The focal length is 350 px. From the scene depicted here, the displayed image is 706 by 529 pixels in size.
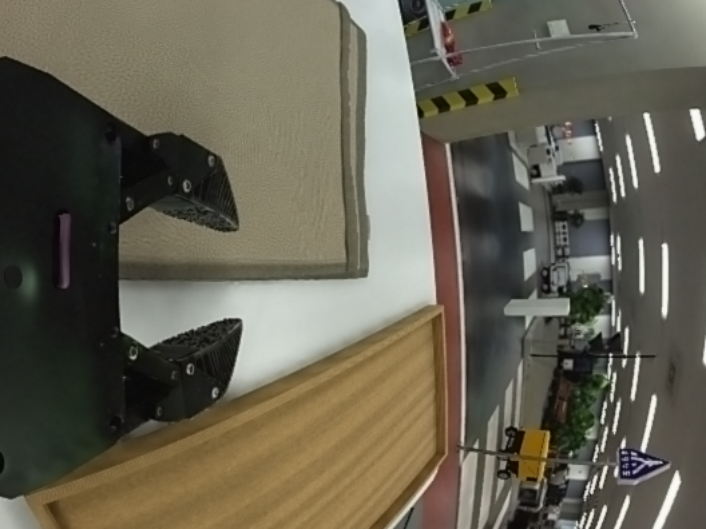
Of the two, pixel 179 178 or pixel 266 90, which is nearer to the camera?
pixel 179 178

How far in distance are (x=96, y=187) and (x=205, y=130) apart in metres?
0.18

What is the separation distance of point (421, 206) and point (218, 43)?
1.175 ft

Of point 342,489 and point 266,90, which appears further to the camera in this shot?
point 342,489

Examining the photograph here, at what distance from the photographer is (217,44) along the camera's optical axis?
0.22 meters

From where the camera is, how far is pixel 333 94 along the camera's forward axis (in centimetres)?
32.7

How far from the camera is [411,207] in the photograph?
472mm

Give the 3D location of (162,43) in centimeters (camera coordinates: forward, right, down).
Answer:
(18.2, -13.2, -15.2)

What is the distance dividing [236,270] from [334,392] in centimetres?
15.6

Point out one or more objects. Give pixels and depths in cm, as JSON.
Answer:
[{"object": "rack", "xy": [432, 24], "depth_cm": 157.6}]

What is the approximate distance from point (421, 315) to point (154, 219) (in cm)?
34.2

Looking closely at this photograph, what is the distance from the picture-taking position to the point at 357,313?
1.198 ft

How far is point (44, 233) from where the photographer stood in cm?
4.8

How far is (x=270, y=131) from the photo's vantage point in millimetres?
266

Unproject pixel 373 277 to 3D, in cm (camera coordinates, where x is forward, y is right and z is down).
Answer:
(39.1, 2.3, 1.4)

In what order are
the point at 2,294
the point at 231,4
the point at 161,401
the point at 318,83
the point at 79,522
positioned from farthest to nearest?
the point at 318,83 > the point at 231,4 > the point at 79,522 > the point at 161,401 > the point at 2,294

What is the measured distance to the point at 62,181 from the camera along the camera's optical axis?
0.169 ft

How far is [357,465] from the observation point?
342 millimetres
